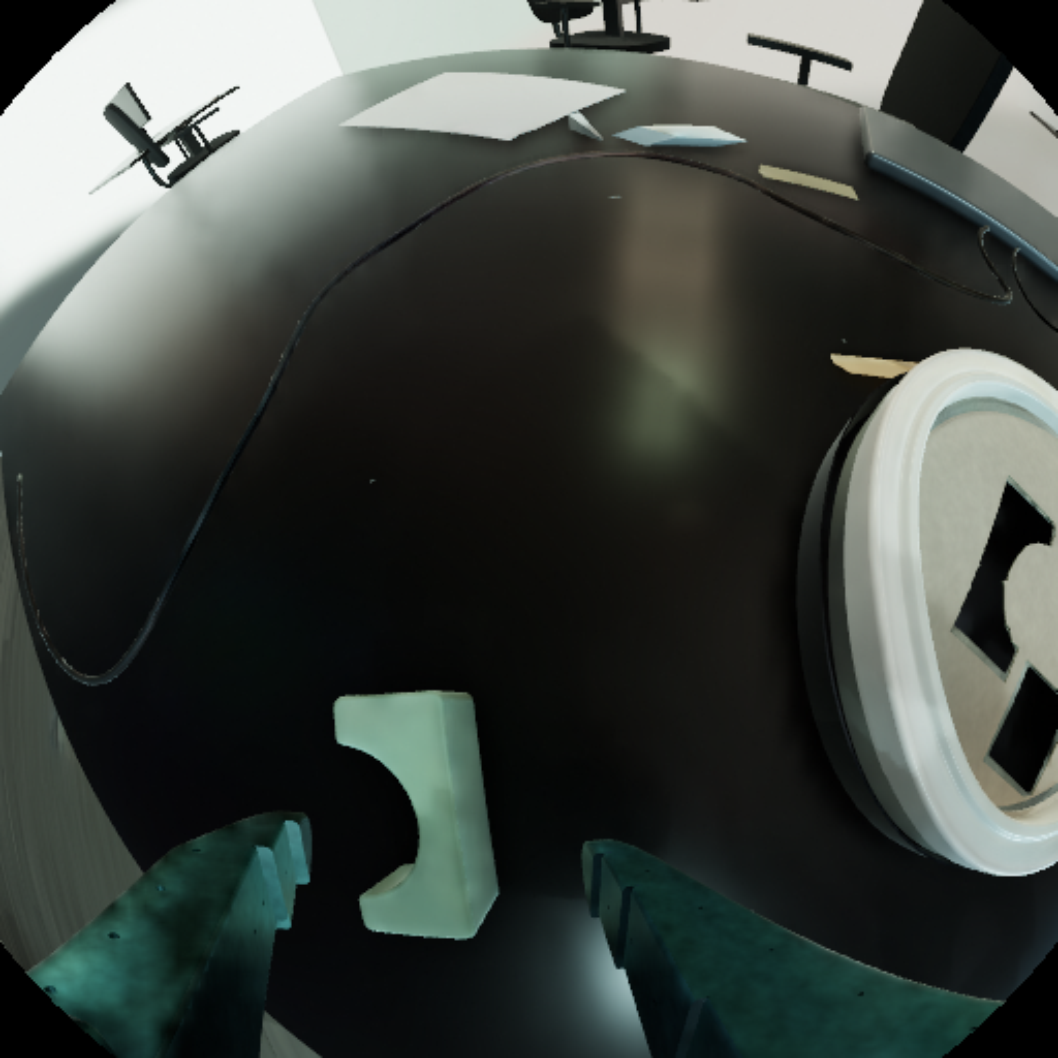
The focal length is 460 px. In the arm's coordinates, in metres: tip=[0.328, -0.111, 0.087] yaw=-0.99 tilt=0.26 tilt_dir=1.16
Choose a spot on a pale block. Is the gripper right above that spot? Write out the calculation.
Pale block: pixel (457, 858)
Going straight down, the gripper lands at: (540, 786)
Offset right in the image ~ -0.015 m
Offset up in the image ~ -0.013 m
Image right, in the arm's axes = (cos(yaw), sin(yaw)) = (cos(-0.99), sin(-0.99)) = (0.549, -0.836)
Image up, in the arm's axes = (-sin(yaw), cos(yaw)) = (0.836, 0.549)
Move = offset right * image right + offset up * image up = -0.015 * (0.549, -0.836) + (-0.013) * (0.836, 0.549) = (-0.019, 0.005) m
New position = tip + move = (0.328, -0.111) + (-0.019, 0.005) = (0.309, -0.106) m
Distance to move = sqrt((-0.019)**2 + 0.005**2) = 0.01965 m
Lined up (within 0.02 m)? 0.01965 < 0.02, so yes
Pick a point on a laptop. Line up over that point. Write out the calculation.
Laptop: pixel (906, 166)
Going straight down, the gripper lands at: (540, 786)
Offset right in the image ~ 0.268 m
Offset up in the image ~ 0.329 m
Image right, in the arm's axes = (cos(yaw), sin(yaw)) = (cos(-0.99), sin(-0.99)) = (0.549, -0.836)
Image up, in the arm's axes = (-sin(yaw), cos(yaw)) = (0.836, 0.549)
Move = offset right * image right + offset up * image up = 0.268 * (0.549, -0.836) + 0.329 * (0.836, 0.549) = (0.422, -0.043) m
New position = tip + move = (0.328, -0.111) + (0.422, -0.043) = (0.750, -0.154) m
Distance to move = sqrt(0.422**2 + (-0.043)**2) = 0.424 m
Lined up before the move (within 0.02 m)? 0.424 >= 0.02, so no
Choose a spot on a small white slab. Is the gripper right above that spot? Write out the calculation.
Small white slab: pixel (713, 135)
Going straight down, the gripper lands at: (540, 786)
Offset right in the image ~ 0.115 m
Offset up in the image ~ 0.328 m
Image right, in the arm's axes = (cos(yaw), sin(yaw)) = (cos(-0.99), sin(-0.99)) = (0.549, -0.836)
Image up, in the arm's axes = (-sin(yaw), cos(yaw)) = (0.836, 0.549)
Move = offset right * image right + offset up * image up = 0.115 * (0.549, -0.836) + 0.328 * (0.836, 0.549) = (0.337, 0.084) m
New position = tip + move = (0.328, -0.111) + (0.337, 0.084) = (0.665, -0.027) m
Distance to move = sqrt(0.337**2 + 0.084**2) = 0.347 m
Lined up (within 0.02 m)? 0.347 >= 0.02, so no
